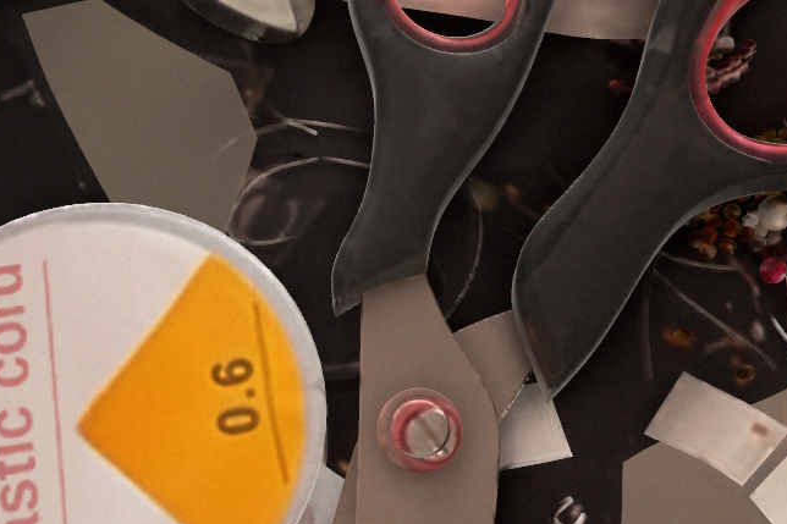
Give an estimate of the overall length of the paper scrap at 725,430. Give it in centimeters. 1.6
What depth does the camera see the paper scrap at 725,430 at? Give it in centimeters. 17.7
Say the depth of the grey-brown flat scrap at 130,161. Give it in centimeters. 19.7
